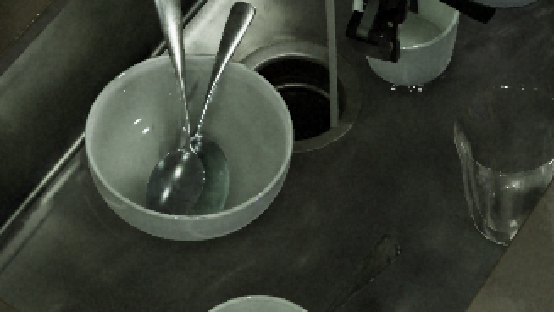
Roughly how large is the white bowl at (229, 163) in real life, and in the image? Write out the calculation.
Actual size: about 16.5 cm
Edges: (84, 146), (293, 146)
Size in the image = 293 - 84 = 209 px
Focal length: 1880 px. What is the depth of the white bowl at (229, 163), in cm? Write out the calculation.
Depth = focal length * actual size / size in the image = 1880 * 16.5 / 209 = 148.4 cm
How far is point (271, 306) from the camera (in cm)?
138.6
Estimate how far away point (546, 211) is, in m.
1.301
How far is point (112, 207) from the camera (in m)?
1.467
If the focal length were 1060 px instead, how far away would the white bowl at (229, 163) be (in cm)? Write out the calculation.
Depth = focal length * actual size / size in the image = 1060 * 16.5 / 209 = 83.7 cm
